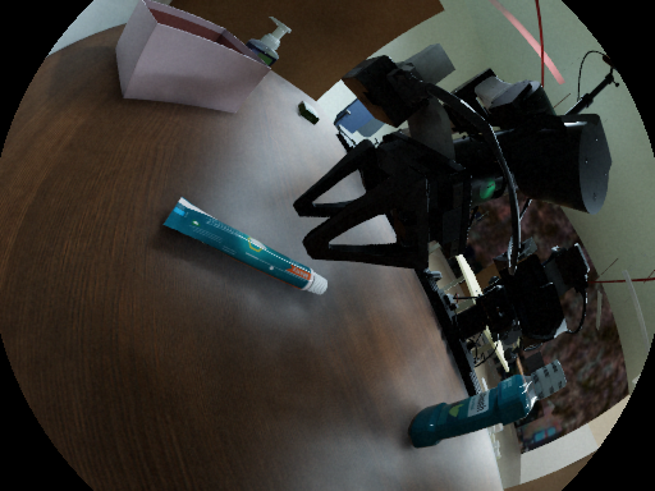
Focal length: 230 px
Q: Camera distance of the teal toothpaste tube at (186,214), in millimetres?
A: 145 mm
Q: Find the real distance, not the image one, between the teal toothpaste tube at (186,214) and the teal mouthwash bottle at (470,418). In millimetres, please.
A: 301 mm
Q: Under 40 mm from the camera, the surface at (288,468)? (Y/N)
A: N
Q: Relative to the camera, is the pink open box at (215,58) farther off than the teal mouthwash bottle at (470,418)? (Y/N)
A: Y
